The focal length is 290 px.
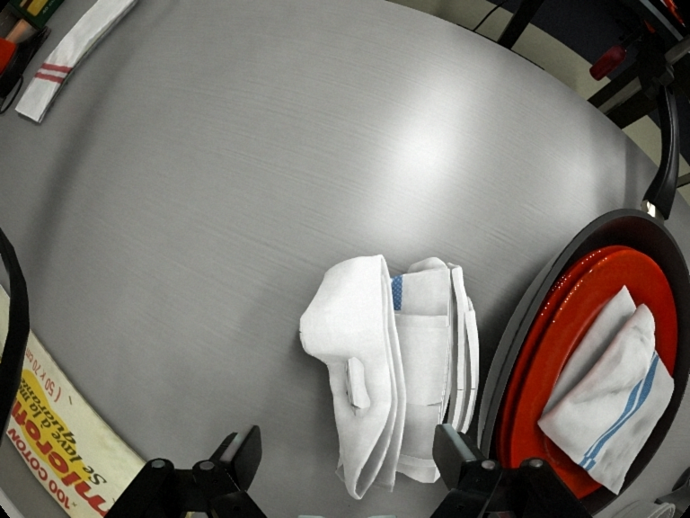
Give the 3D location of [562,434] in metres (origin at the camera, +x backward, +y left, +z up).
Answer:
(-0.149, -0.165, -0.133)

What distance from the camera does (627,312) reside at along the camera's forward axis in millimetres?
171

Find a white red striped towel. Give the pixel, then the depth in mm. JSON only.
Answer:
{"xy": [124, 12], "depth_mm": 227}

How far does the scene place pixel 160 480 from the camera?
0.06 m

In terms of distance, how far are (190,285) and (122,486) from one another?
0.27 metres

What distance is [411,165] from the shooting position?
0.21 m

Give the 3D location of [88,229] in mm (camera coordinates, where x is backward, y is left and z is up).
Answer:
(-214, 259, 29)

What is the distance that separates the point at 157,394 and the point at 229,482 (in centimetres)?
18.9

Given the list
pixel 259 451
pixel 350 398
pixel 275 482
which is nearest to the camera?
pixel 259 451

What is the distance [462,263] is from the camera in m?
0.21

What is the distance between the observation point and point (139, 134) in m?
0.22

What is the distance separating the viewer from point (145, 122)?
22.0 cm

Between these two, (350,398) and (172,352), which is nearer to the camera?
(350,398)

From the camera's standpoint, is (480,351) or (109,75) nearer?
(480,351)

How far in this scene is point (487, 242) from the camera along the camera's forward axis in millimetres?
210

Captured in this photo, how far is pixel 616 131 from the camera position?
218mm

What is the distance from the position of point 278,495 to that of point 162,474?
18.9 centimetres

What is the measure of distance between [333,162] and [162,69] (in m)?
0.23
